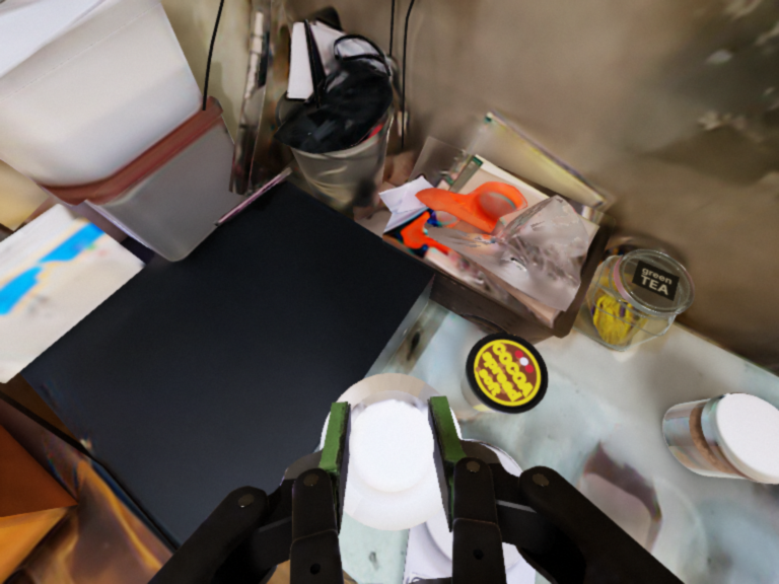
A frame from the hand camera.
[INFO] gripper line to the grey tub at (173, 226), vertical (wrist cam): Up by 2 inches.
[INFO] L/R offset from the gripper to the grey tub at (173, 226): Left by 10 inches.
[INFO] the grey tub at (173, 226) camera range: 17 inches.
